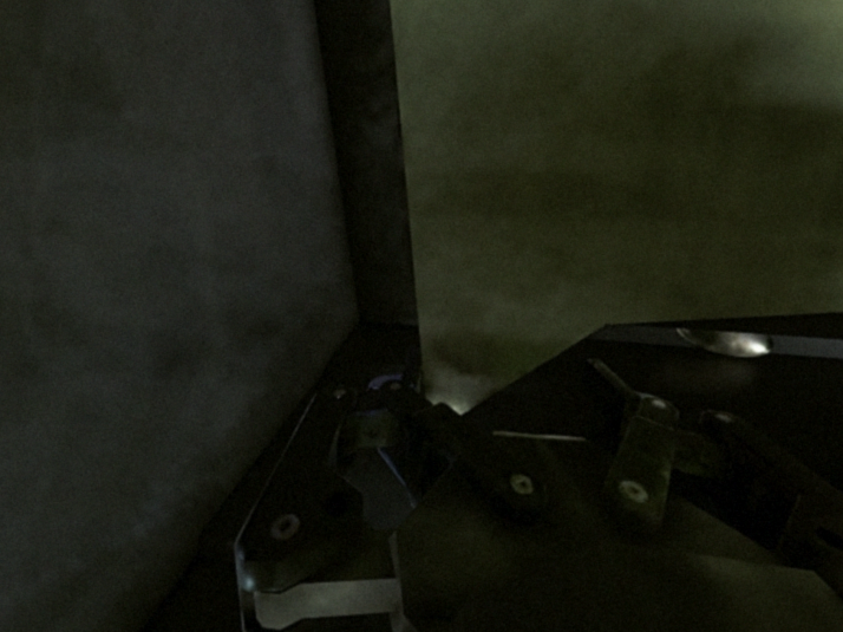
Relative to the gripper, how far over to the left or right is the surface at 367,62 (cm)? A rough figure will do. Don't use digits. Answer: left eight centimetres
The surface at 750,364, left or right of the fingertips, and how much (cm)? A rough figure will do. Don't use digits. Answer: right eighteen centimetres
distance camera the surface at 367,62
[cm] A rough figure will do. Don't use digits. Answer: eighteen centimetres
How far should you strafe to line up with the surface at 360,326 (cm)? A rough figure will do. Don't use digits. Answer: left ten centimetres
